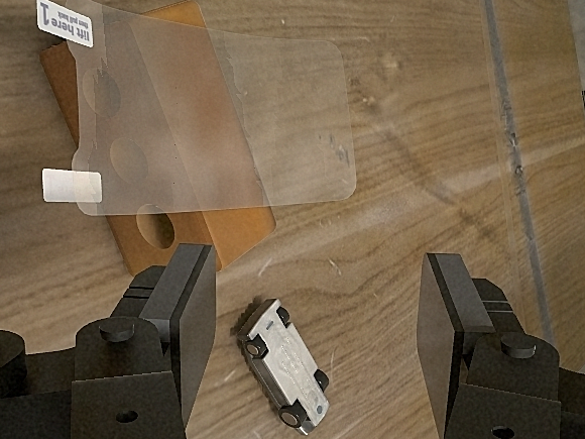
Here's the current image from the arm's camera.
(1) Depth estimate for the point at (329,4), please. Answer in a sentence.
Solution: The distance from the camera to the point at (329,4) is 48.1 centimetres.
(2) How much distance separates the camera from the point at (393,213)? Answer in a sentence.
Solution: The point at (393,213) sits 51.6 centimetres from the camera.
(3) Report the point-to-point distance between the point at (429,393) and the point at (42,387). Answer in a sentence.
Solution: A straight line from the point at (429,393) to the point at (42,387) would be 7.0 centimetres long.
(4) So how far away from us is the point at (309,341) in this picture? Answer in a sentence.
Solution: The image puts the point at (309,341) at a depth of 43.1 centimetres.
